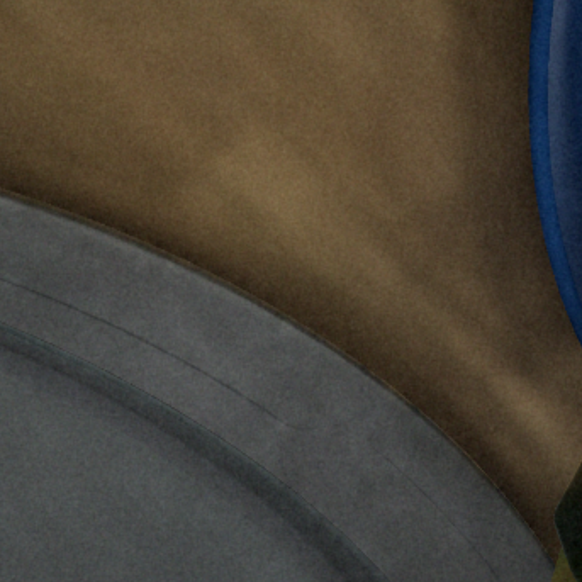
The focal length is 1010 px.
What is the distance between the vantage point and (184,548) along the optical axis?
17.3cm

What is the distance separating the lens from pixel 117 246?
13.3cm

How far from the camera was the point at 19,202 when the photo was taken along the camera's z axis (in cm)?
13.0

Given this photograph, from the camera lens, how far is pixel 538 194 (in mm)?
116

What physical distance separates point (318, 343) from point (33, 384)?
0.153ft

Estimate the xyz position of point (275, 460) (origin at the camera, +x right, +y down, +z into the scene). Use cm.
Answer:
(-0.2, 2.5, 15.2)

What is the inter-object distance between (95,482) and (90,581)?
0.075ft

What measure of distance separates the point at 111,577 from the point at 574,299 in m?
0.10

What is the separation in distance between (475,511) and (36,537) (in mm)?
74

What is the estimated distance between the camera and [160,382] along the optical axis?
0.477ft

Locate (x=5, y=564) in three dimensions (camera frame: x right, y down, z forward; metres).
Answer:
(-0.050, 0.048, 0.176)

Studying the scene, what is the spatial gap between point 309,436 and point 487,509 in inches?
1.19

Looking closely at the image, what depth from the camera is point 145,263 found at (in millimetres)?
134

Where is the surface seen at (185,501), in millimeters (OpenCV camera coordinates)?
(-17, 35, 168)

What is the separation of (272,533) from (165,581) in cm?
2.2

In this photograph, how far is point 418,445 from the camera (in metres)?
0.15

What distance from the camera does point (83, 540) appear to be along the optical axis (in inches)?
6.79

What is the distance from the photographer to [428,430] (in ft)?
0.48
